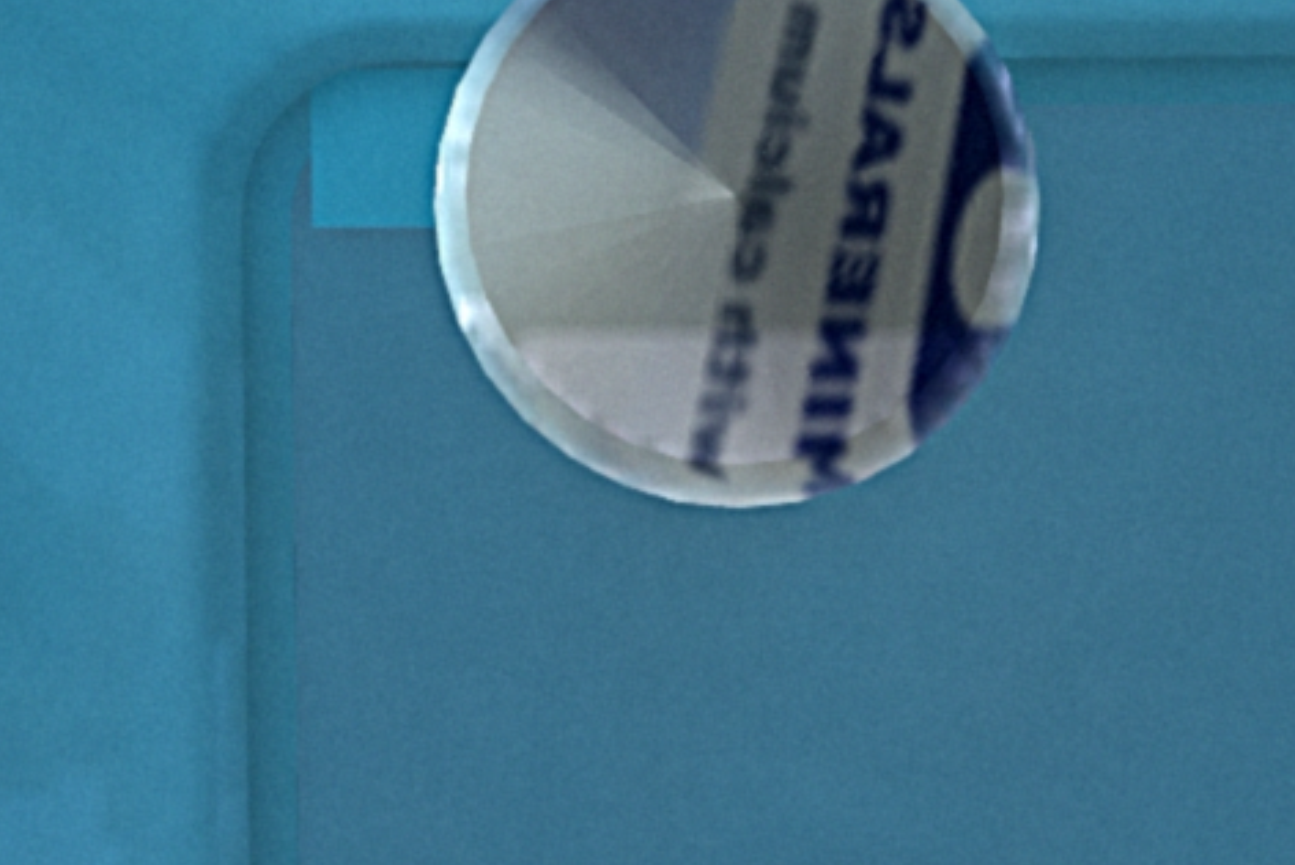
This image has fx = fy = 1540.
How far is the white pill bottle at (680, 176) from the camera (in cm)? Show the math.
True size ≈ 4.1 cm
Endpoints: (466, 69), (1006, 339)
Size in the image = √((1006 − 466)² + (339 − 69)²) = 604 px
Distance from the camera = focal length × true size ÷ size in the image = 1540 × 4.1 ÷ 604 = 10.5 cm
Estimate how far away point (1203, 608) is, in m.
0.200
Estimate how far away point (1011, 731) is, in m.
0.200
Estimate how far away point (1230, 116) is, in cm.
20.0
